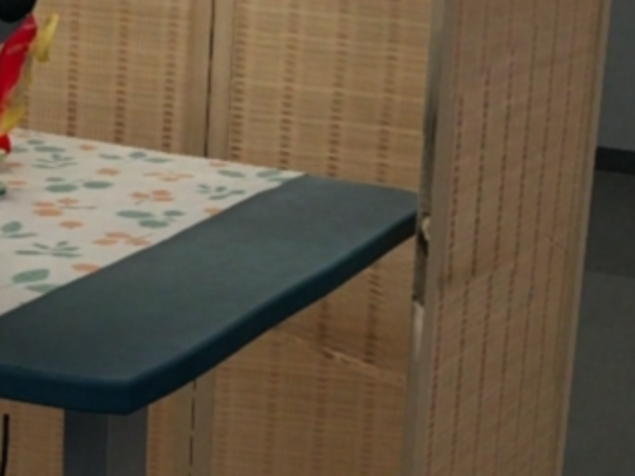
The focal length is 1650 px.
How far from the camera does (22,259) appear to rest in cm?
149.6

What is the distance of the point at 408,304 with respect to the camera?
84.68 inches

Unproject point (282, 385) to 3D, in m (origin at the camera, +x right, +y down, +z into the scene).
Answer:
(-0.046, 0.197, 2.212)

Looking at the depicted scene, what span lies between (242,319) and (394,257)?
79.2 cm

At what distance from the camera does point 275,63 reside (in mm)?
2119

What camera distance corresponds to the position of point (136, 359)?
125.5 cm

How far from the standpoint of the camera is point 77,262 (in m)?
1.49

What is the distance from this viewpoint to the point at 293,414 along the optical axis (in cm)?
221.9

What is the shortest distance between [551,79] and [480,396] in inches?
14.63

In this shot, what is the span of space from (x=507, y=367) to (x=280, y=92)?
0.49m

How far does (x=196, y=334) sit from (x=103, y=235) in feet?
0.99

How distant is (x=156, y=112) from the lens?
2.17m

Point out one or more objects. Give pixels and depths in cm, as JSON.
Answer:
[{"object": "colourful streamer toy", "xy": [11, 59], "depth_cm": 169.1}]

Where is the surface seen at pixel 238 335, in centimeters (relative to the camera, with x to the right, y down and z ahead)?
(-6.4, 8.0, 135.7)

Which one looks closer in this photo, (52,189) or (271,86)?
(52,189)

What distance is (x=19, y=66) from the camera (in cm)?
168.9

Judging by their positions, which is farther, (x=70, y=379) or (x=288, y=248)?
(x=288, y=248)

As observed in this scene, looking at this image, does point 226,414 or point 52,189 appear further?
point 226,414
